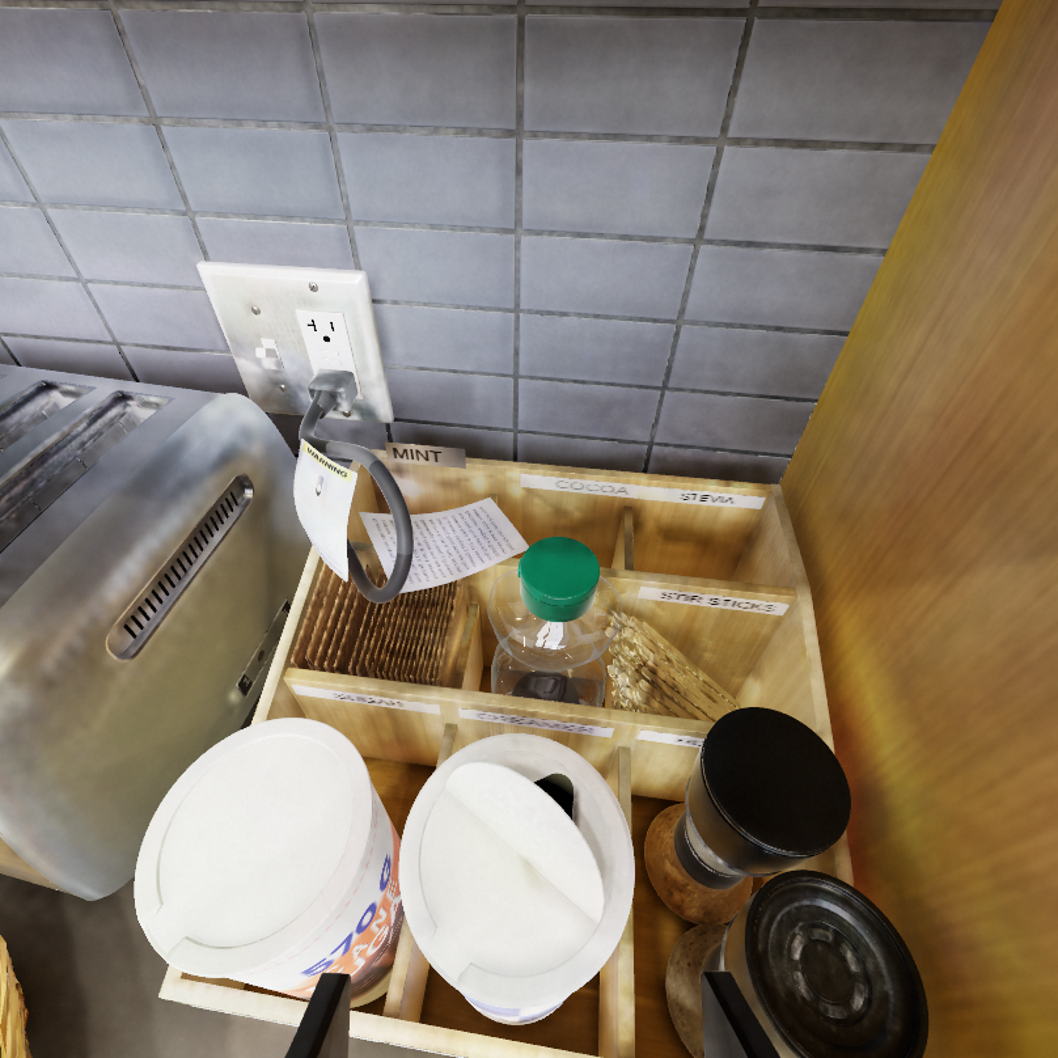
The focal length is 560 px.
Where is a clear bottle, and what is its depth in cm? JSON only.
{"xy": [582, 616], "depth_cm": 28.4}
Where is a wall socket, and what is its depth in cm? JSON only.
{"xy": [313, 318], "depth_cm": 36.3}
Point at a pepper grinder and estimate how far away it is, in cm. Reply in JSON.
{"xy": [771, 802], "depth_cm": 22.7}
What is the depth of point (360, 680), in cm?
31.2
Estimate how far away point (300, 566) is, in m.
0.42
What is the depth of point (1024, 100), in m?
0.21
